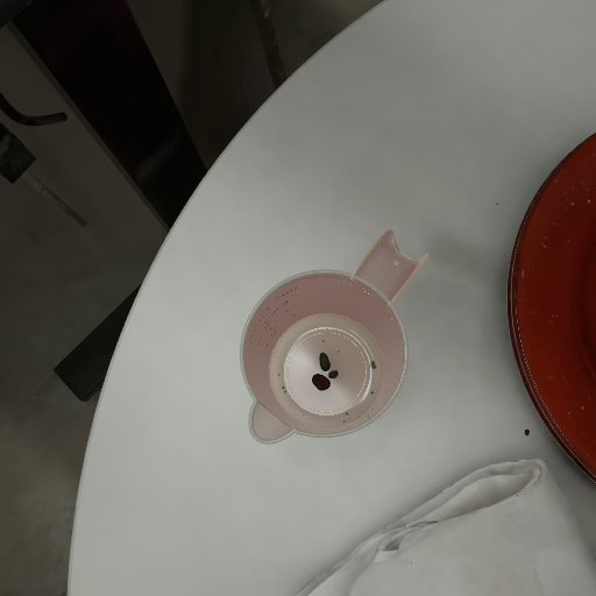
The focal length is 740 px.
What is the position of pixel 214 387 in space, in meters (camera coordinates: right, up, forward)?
(-0.050, -0.054, 0.447)

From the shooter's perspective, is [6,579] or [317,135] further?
[6,579]

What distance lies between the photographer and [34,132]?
130.1 centimetres

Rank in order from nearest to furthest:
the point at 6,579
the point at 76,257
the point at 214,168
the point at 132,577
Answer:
the point at 132,577, the point at 214,168, the point at 6,579, the point at 76,257

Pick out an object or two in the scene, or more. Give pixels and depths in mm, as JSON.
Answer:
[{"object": "translucent pink container", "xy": [306, 341], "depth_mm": 448}]

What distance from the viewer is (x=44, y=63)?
0.56 meters

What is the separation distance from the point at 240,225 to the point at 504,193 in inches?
6.61

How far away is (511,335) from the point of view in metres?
0.42

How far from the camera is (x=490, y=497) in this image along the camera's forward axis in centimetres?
40.0

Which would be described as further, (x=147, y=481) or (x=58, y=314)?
(x=58, y=314)

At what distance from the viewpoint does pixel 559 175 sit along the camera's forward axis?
16.97 inches

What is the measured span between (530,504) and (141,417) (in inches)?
8.94

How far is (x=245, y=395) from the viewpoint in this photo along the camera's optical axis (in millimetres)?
445

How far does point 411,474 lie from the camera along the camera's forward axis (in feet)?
1.41

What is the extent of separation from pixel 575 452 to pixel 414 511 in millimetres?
93

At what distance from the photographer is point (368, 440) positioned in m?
0.43

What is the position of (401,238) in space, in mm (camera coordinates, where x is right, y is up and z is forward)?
(64, 38, 461)

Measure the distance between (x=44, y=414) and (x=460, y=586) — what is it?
96.2cm
